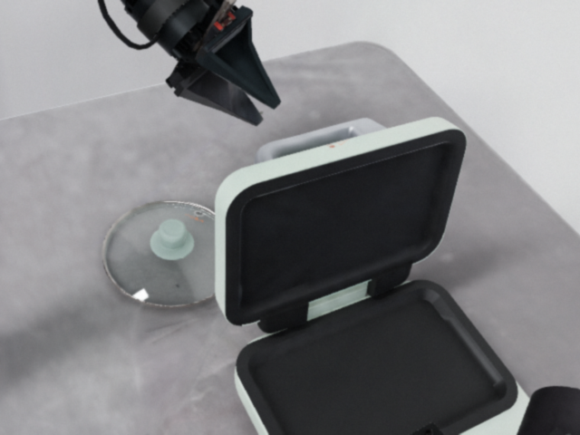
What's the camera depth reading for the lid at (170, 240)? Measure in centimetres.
79.9cm.
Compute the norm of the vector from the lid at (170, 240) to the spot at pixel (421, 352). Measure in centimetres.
29.7cm.
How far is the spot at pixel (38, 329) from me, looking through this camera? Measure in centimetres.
75.4cm.
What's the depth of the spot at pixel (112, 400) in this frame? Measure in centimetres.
71.4cm.
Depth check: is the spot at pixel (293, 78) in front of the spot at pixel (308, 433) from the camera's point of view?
No.
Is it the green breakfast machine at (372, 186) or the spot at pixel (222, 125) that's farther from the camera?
The spot at pixel (222, 125).
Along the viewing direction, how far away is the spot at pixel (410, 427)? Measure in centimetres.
68.8cm.
